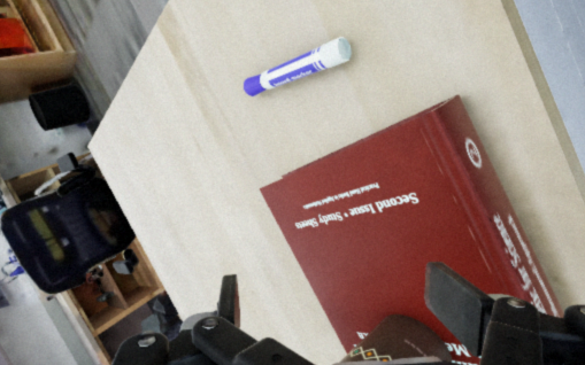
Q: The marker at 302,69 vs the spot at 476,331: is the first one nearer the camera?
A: no
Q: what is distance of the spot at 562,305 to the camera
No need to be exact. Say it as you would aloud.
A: twenty-five centimetres
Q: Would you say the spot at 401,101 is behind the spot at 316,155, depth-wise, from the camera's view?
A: no
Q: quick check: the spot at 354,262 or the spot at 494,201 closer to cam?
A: the spot at 494,201
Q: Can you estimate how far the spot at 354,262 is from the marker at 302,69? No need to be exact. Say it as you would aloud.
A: eighteen centimetres
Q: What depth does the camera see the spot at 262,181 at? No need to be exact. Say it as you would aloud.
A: forty-one centimetres
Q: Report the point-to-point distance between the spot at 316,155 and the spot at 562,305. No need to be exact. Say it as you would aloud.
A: twenty-two centimetres
